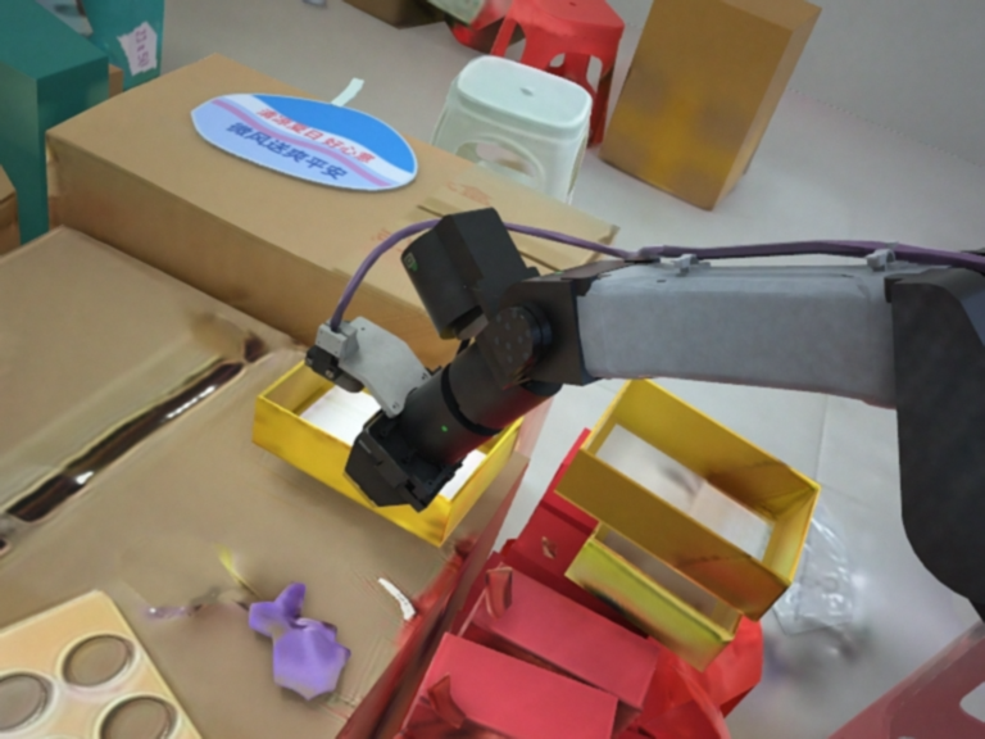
Query: Camera-to-hand fan located at <337, 143> range? (Unit: centimeters)
Result: 104.9 cm
Query: Out of the yellow box located at <699, 465> and the purple toy located at <314, 666>, which is closer in?
Result: the purple toy
Query: Can u tell how long the yellow box located at <699, 465> is
(Unit: centimeters)
Result: 18.9 cm
Query: What's the distance between the purple toy located at <314, 666> and the yellow box located at <699, 465>? (Unit: centimeters)
Result: 34.6 cm
